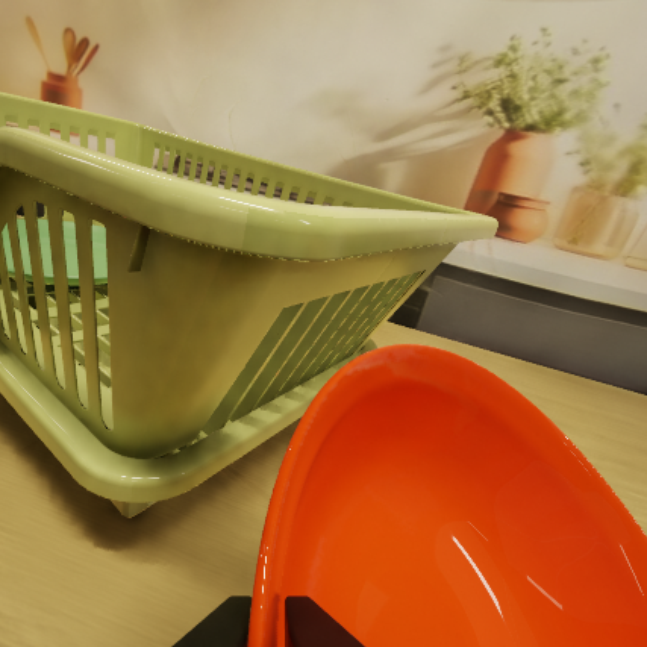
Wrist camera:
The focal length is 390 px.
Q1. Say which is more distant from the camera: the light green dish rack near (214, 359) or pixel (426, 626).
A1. light green dish rack near (214, 359)

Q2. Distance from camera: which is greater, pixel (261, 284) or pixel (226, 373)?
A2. pixel (226, 373)

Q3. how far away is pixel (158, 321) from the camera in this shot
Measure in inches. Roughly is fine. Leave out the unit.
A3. 5

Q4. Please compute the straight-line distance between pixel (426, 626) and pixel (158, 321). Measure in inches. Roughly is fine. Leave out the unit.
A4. 5

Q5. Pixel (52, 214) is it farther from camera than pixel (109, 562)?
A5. No

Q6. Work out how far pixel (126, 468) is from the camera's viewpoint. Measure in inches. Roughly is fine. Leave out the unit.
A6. 6

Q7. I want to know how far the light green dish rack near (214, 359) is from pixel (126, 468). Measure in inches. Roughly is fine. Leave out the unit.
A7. 3

